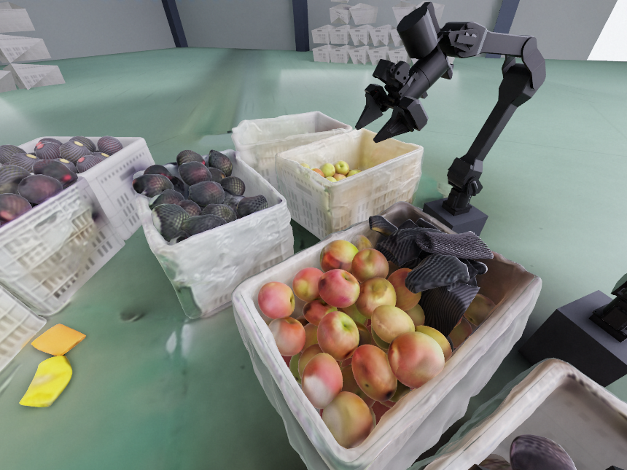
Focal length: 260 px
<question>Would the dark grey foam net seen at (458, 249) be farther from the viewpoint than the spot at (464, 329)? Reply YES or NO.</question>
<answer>NO</answer>
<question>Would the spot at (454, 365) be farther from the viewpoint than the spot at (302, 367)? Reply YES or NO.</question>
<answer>NO</answer>
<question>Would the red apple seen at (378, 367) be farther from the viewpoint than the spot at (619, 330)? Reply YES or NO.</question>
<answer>NO</answer>
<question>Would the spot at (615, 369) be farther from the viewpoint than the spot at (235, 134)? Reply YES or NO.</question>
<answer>NO</answer>
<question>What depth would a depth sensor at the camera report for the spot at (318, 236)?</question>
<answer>roughly 104.6 cm</answer>
